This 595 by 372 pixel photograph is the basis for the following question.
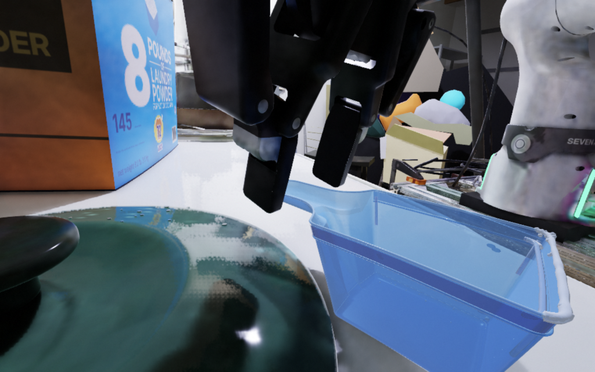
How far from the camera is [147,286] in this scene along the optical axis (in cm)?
11.3

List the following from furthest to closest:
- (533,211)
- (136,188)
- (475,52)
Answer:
(475,52) → (533,211) → (136,188)

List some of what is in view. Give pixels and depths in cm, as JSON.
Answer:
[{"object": "blue scoop", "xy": [462, 309], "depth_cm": 7.5}]

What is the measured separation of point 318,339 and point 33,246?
0.102 metres

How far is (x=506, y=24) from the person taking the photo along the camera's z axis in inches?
19.08

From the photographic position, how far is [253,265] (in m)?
0.134

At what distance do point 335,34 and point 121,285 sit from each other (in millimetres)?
129

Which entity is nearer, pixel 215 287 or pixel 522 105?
pixel 215 287

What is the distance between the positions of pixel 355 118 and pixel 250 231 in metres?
0.095

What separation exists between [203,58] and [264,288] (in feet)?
0.302

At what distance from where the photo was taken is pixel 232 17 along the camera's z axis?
6.6 cm

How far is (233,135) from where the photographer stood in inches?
4.24

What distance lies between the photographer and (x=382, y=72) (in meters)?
0.126

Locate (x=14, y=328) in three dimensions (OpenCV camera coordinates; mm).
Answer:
(-96, 48, 91)

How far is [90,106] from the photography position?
23.5 centimetres

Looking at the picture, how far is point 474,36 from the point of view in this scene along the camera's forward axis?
2.185 feet

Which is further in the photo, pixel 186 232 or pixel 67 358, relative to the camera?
pixel 186 232

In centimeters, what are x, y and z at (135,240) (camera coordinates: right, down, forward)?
(-8.7, 2.9, 14.6)
